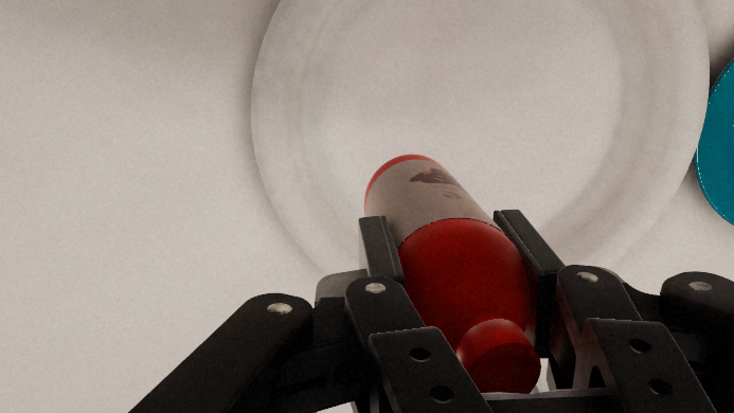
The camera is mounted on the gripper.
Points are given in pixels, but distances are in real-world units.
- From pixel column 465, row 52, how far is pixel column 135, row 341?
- 19 cm
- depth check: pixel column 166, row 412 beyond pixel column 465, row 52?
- No
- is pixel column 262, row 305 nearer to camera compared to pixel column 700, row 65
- Yes
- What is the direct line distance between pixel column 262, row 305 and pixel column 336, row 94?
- 15 cm
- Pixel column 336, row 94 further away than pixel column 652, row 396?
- Yes
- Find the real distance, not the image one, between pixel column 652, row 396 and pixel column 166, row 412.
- 7 cm
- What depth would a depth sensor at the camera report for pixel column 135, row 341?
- 30 cm
